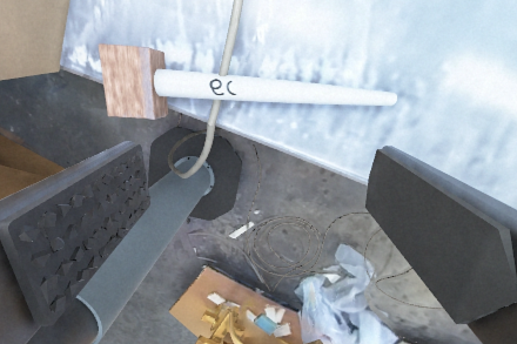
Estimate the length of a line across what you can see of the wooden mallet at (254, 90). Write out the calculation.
Physical size ≈ 38.4 cm
Edges: (103, 79), (395, 102)
Size in the image = √((395 − 103)² + (102 − 79)²) = 293 px
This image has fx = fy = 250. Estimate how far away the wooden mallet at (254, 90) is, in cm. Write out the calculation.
Distance from the camera = focal length × physical size ÷ size in the image = 250 × 38.4 ÷ 293 = 32.8 cm
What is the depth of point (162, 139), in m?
1.15
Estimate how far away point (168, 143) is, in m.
1.15
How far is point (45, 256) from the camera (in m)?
0.05
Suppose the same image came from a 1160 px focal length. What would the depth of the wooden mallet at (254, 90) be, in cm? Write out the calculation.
Distance from the camera = focal length × physical size ÷ size in the image = 1160 × 38.4 ÷ 293 = 152.0 cm
